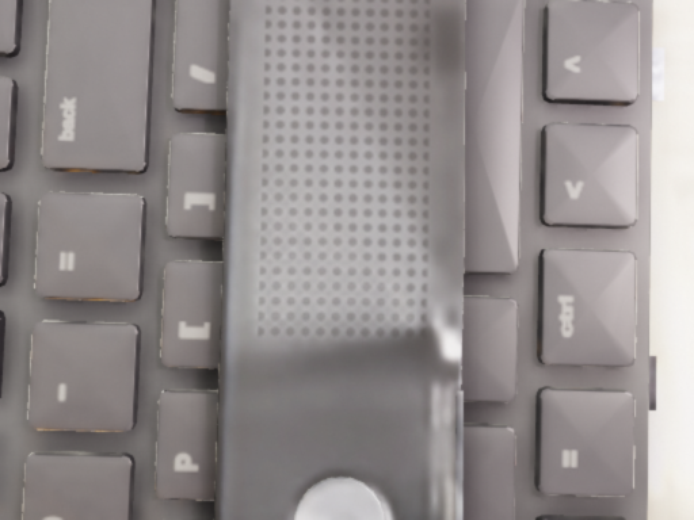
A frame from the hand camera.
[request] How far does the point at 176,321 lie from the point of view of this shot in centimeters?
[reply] 12.5 cm
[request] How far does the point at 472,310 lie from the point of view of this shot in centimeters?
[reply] 12.7 cm
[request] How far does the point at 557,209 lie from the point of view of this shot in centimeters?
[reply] 12.9 cm
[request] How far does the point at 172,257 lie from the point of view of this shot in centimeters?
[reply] 12.8 cm
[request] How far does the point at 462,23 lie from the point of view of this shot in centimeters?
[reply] 12.6 cm
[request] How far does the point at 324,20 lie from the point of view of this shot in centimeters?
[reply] 12.6 cm
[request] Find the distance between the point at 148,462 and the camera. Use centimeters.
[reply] 12.6 cm
